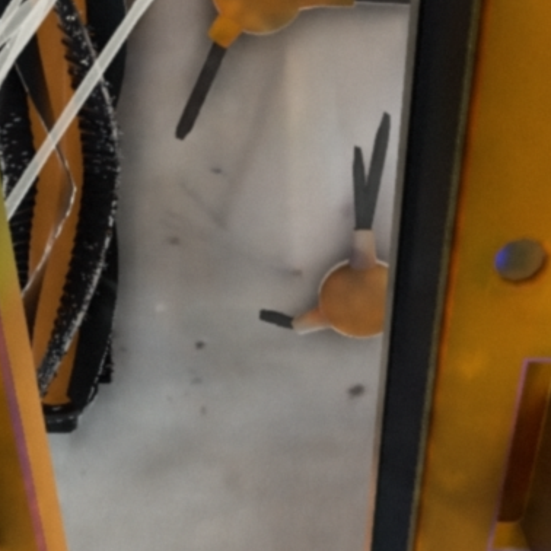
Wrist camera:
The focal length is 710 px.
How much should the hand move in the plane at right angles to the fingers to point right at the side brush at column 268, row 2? right: 0.0 centimeters, up: 5.0 centimeters
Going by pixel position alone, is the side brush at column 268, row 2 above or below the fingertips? above
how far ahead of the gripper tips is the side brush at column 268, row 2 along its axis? 12.8 centimeters
